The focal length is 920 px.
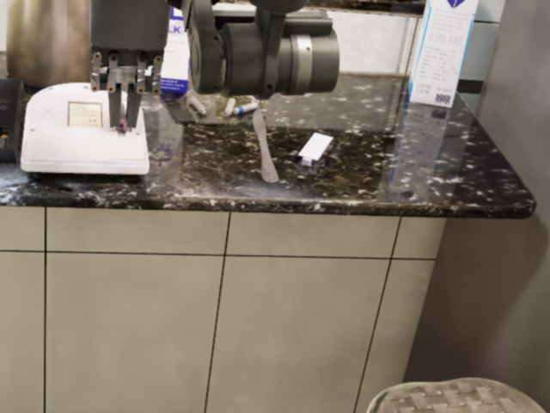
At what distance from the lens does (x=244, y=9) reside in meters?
1.497

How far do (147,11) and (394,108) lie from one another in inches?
20.68

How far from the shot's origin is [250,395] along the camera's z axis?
1.953m

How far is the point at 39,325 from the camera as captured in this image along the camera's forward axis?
5.810 feet

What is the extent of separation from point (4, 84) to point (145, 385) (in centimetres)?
79.2

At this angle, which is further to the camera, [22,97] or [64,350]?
[64,350]

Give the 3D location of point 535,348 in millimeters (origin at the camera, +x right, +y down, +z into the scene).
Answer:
(389, 212, 1378)

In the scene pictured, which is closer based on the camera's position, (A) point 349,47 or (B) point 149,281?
(A) point 349,47

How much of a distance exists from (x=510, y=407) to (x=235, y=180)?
0.467 metres

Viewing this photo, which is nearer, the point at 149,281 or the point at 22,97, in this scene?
the point at 22,97

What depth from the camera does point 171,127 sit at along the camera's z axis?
1329 millimetres

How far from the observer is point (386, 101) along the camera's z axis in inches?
59.49

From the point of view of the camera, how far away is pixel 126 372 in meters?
1.868

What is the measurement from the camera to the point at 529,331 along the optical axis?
139.9cm

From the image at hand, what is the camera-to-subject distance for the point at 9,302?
1732 millimetres

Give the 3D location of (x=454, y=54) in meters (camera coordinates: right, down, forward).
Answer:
(0.285, -0.242, 1.474)

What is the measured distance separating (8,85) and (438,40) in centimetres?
66.3
